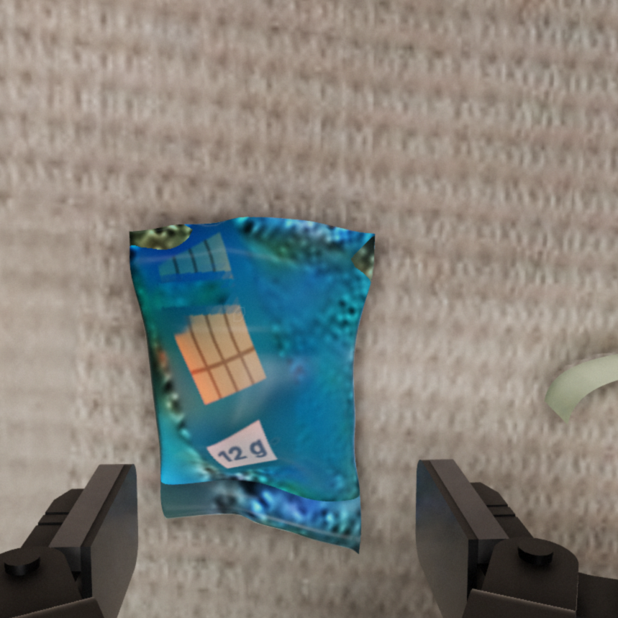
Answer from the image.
How far into the scene is the pale green strip at x=601, y=370, counting from the camera?
(A) 8.1in
(B) 13.9in
(A) 8.1in

distance camera the blue snack packet at x=205, y=299
(A) 10.6in
(B) 7.5in
(B) 7.5in

Work out how far pixel x=316, y=406 is from the camera's viewpoint.
(A) 14.9in
(B) 7.6in
(B) 7.6in

is pixel x=417, y=58 further away than 4in from cam
(A) Yes
(B) No
(A) Yes

What's the camera's distance to pixel x=588, y=262?
(A) 4.2in
(B) 8.3in
(B) 8.3in

How far off is the pale green strip at x=601, y=370 from the blue snack packet at x=205, y=299?
(A) 4.4in
(B) 6.4in
(A) 4.4in

